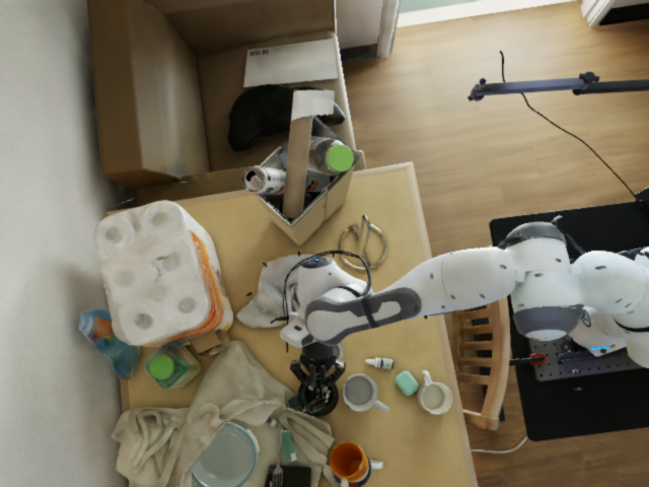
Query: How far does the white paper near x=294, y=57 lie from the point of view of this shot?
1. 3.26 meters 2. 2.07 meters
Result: 2
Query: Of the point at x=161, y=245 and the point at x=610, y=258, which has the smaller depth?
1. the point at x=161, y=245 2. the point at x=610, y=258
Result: 2
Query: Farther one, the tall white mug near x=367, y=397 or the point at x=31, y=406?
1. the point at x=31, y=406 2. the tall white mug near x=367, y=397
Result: 2
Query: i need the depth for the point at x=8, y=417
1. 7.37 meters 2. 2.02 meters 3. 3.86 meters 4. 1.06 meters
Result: 4
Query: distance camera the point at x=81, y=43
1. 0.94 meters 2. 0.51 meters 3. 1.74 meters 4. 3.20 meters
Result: 3
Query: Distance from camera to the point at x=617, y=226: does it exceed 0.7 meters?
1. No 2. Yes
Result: 2
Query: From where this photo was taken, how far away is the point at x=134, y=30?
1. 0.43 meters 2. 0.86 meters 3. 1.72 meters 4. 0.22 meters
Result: 3
